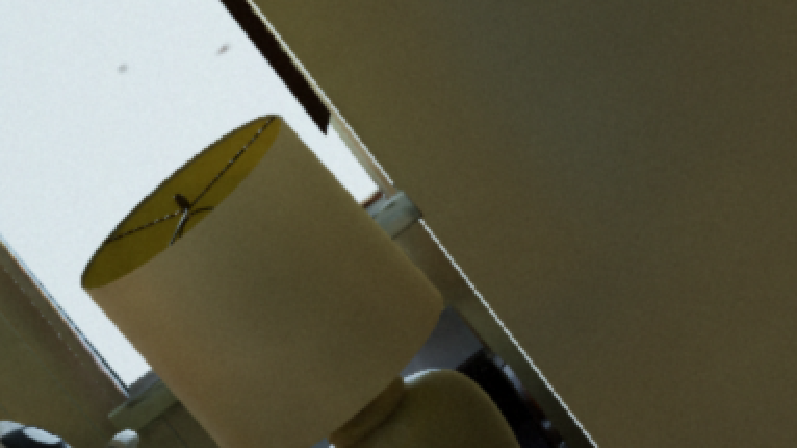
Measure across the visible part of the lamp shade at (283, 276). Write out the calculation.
Real size ~ 28.0 cm
Opposite edges: (164, 381), (362, 208)
Apparent size = sqrt((362 - 164)**2 + (381 - 208)**2) = 263 px
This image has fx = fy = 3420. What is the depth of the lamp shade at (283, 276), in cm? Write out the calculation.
Distance from the camera = focal length * real size / apparent size = 3420 * 28.0 / 263 = 364.1 cm
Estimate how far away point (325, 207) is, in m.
3.627
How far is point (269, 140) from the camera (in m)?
3.771
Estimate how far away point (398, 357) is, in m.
3.632
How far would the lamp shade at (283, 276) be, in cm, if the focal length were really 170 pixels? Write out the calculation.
Distance from the camera = focal length * real size / apparent size = 170 * 28.0 / 263 = 18.1 cm
